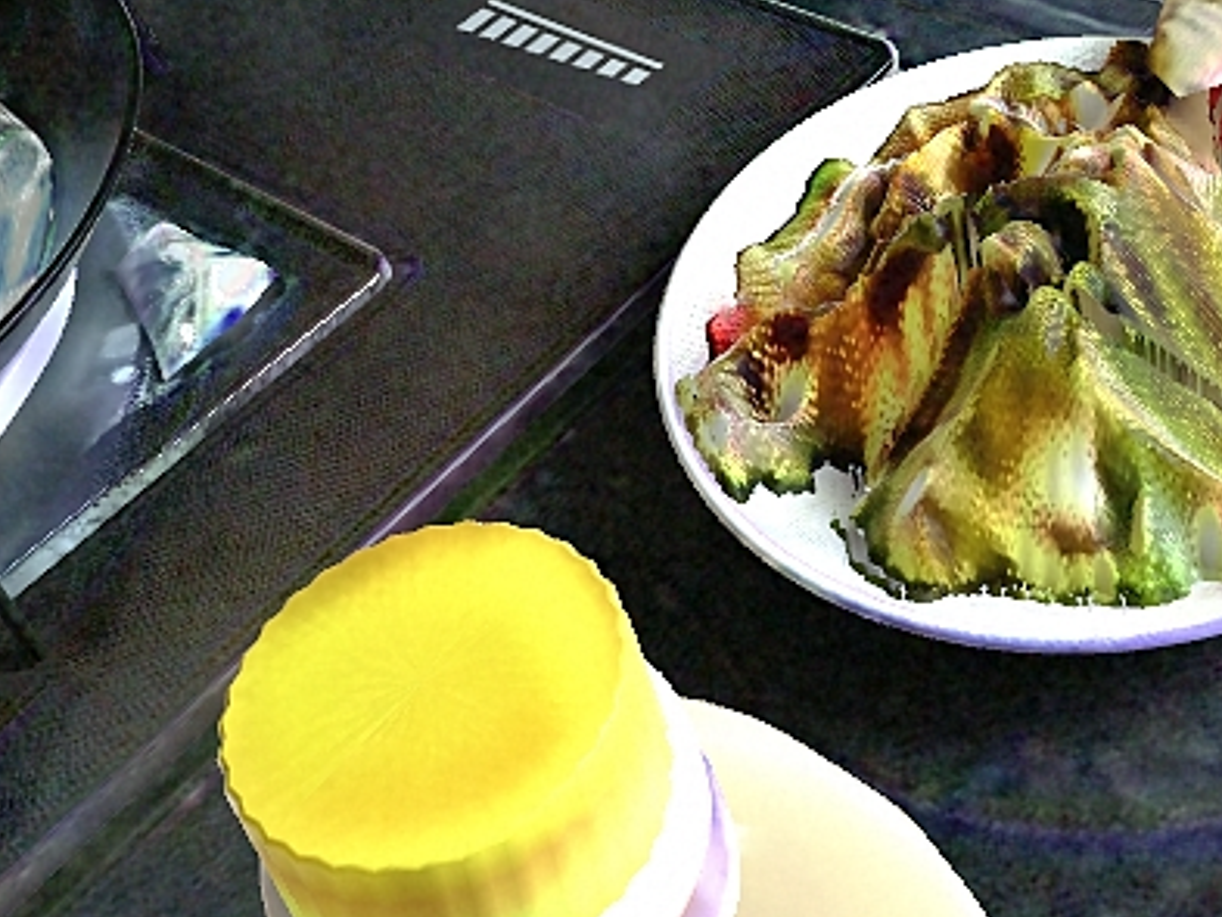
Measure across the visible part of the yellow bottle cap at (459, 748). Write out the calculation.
Physical size ≈ 2.7 cm
Endpoints: (261, 859), (640, 649)
Size in pixels = √((640 - 261)² + (859 - 649)²) = 433 px
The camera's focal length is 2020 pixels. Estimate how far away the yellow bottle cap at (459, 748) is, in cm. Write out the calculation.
Distance from the camera = focal length · physical size / size in pixels = 2020 · 2.7 / 433 = 12.6 cm
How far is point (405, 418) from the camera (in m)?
0.438
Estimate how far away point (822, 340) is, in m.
0.406
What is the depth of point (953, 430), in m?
0.372
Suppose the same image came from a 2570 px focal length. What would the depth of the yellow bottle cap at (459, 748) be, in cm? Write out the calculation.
Distance from the camera = focal length · physical size / size in pixels = 2570 · 2.7 / 433 = 16.0 cm
